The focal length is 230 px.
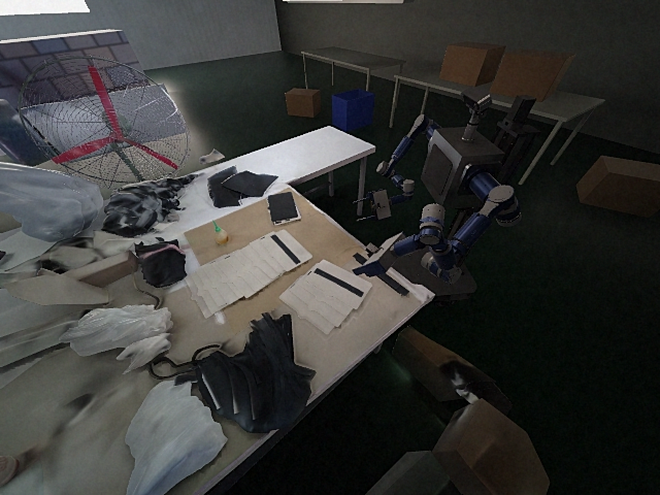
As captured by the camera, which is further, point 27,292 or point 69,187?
point 69,187

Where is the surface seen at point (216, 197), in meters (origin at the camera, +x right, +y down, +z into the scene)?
(-0.752, -0.330, 1.541)

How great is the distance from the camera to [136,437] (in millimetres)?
693

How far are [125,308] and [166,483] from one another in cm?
63.9

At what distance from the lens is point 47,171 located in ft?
4.249

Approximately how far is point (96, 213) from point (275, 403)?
4.932ft

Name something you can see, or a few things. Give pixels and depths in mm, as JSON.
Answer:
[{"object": "white plastic bag", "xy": [165, 449], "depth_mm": 652}, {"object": "large grey plastic bag", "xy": [64, 204], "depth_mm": 1243}, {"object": "fan", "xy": [113, 121], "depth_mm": 1395}, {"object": "dark grey panel", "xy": [284, 205], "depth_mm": 1474}, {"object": "white rectangular panel", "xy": [340, 282], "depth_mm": 1082}]

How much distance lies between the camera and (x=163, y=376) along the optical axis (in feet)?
2.712

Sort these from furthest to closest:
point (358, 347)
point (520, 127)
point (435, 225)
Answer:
point (520, 127)
point (358, 347)
point (435, 225)

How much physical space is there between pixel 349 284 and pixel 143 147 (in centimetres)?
156.8

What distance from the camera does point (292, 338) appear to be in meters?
0.919

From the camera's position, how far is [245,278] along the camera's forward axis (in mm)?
1101

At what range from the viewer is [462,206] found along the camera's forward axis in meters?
1.117

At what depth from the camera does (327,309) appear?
99.3 centimetres

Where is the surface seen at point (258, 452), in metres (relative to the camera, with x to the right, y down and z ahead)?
(-0.350, 1.000, 1.140)

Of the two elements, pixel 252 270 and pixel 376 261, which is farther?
pixel 252 270

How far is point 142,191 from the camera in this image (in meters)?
1.468

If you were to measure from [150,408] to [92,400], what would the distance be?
26.6 centimetres
